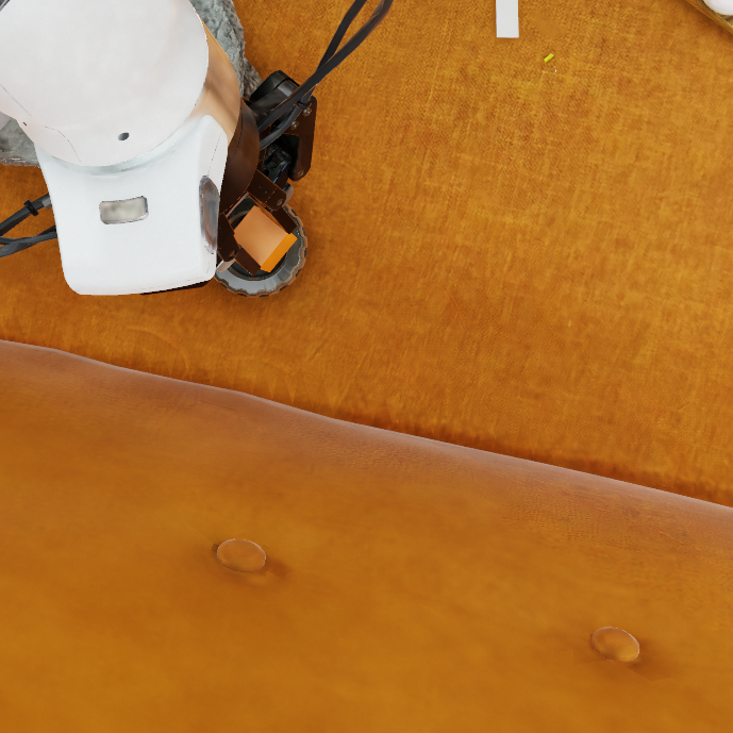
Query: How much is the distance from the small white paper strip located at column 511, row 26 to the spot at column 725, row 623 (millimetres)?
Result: 383 mm
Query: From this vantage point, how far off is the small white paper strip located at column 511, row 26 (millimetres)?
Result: 929 mm
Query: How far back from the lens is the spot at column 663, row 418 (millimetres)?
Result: 945 mm
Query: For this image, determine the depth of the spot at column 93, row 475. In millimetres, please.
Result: 744 mm
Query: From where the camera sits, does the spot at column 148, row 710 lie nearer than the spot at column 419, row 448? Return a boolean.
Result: true
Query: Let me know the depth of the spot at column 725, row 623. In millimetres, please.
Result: 746 mm
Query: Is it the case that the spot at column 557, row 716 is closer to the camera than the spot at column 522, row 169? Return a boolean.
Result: true
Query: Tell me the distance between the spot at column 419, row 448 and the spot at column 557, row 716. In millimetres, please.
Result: 215 mm
